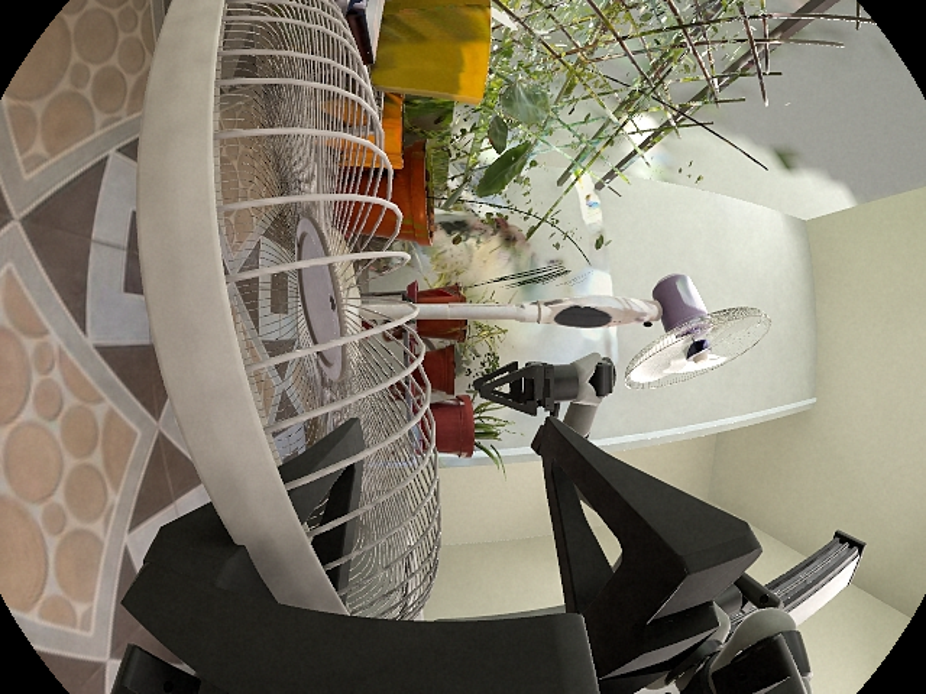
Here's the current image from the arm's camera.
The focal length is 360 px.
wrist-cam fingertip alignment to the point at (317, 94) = left: 7.0 cm / up: 12.7 cm
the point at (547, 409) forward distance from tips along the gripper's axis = 28.5 cm
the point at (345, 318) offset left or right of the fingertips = left: 6.3 cm
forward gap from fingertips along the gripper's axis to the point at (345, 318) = 9.9 cm
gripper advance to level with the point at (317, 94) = 10.5 cm
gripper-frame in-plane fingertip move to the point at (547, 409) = right: 12.6 cm / down: 22.1 cm
